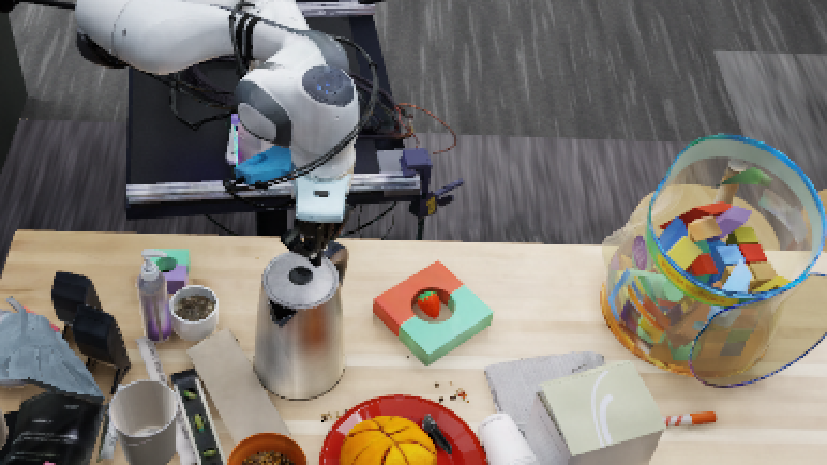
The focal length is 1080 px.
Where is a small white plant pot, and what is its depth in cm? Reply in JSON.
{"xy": [200, 305], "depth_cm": 184.7}
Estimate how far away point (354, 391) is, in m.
1.78
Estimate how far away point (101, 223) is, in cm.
332.0
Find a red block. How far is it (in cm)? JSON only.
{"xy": [431, 277], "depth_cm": 191.3}
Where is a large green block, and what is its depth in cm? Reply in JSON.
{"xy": [472, 307], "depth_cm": 186.7}
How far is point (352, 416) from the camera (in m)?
1.72
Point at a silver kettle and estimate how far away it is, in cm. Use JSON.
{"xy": [298, 361], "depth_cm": 169.5}
